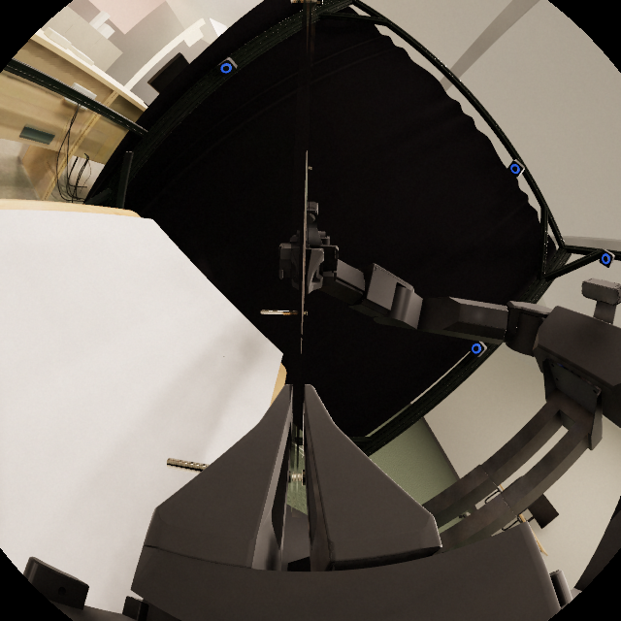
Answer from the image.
Which is further into the scene, point column 461, row 127 or point column 546, row 381? -> point column 461, row 127
Out of point column 208, row 487 and point column 451, row 130, which is closer in? -> point column 208, row 487
Point column 505, row 217 is how far from the camera (meters)? Just the number. -> 1.239
